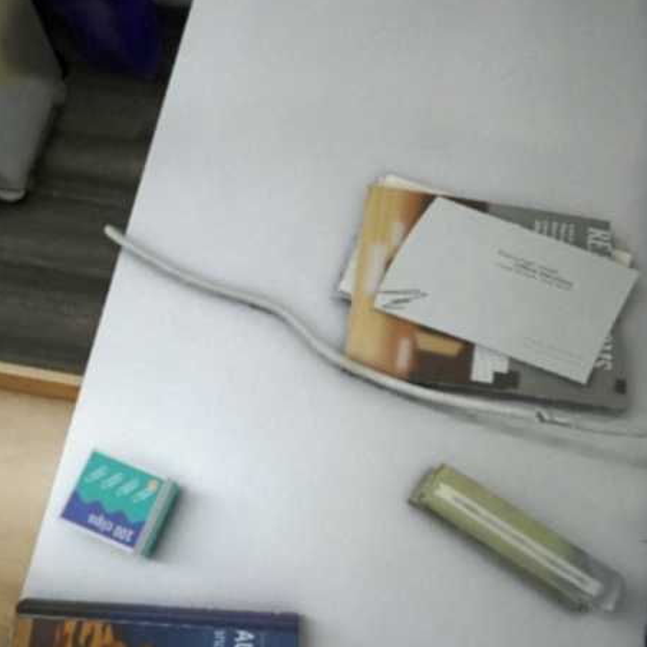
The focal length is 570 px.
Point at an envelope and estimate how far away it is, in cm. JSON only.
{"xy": [449, 286], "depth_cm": 57.2}
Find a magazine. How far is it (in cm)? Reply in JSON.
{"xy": [458, 366], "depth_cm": 55.1}
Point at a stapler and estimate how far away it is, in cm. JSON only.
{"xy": [441, 499], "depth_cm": 48.8}
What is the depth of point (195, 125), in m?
0.66
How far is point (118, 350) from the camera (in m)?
0.59
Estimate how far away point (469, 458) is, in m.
0.55
